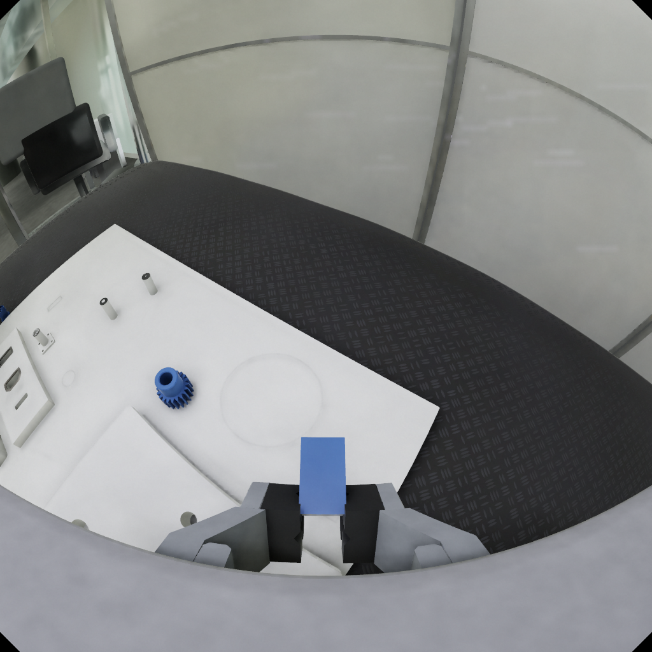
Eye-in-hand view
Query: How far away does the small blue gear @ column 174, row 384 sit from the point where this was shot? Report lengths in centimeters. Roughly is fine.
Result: 16 centimeters
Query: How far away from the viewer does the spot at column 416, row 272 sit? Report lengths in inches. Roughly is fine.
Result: 10 inches
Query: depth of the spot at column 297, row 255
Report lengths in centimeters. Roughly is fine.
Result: 27 centimeters
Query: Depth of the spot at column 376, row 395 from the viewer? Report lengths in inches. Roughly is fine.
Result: 7 inches
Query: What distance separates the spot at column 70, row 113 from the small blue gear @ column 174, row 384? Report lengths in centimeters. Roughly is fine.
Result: 183 centimeters
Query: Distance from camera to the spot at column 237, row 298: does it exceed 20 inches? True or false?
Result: False
